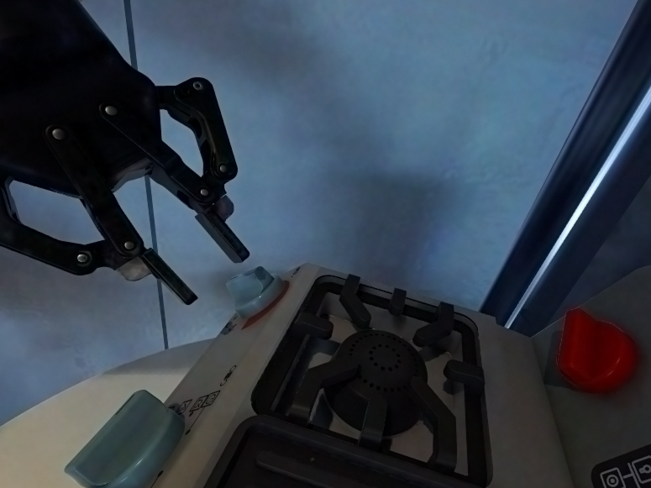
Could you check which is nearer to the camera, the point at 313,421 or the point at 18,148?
point at 18,148
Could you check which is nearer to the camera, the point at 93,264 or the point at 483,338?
point at 93,264
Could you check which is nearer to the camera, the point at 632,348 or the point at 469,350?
point at 632,348
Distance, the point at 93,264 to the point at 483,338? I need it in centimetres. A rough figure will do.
23
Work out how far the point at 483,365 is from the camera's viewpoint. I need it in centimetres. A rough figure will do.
21
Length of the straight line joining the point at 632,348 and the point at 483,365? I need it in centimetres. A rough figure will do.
8
